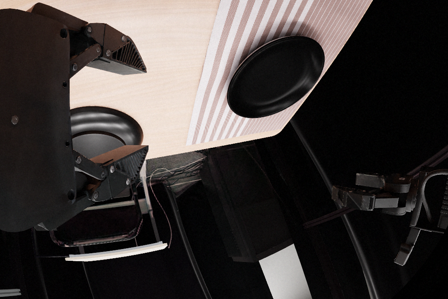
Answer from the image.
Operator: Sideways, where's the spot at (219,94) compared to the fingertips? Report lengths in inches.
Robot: 2.5 right
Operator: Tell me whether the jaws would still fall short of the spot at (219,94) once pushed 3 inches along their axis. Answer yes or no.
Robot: Yes
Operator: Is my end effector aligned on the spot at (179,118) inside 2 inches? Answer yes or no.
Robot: Yes
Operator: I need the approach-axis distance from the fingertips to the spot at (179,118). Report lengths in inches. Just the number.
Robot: 8.2
